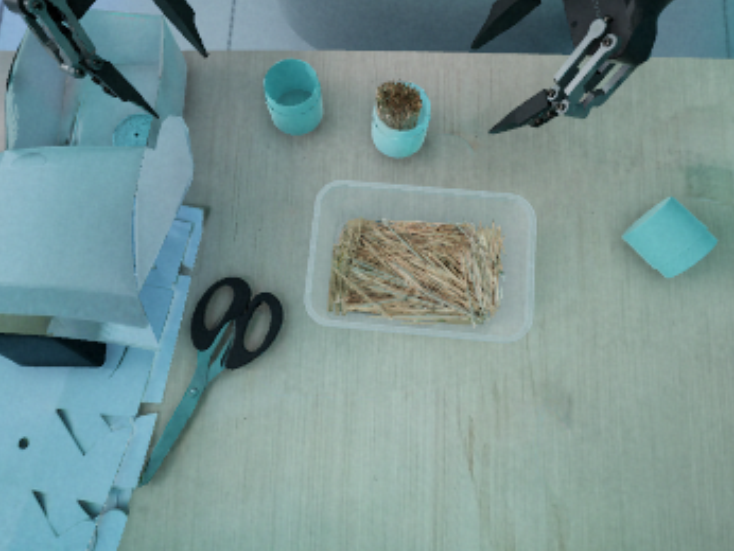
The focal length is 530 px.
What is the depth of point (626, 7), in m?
0.307
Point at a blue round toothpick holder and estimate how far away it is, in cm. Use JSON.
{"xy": [393, 143], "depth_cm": 48.5}
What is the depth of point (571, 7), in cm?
33.7
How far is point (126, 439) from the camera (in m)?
0.470
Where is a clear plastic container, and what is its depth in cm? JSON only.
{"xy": [505, 327], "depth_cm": 45.0}
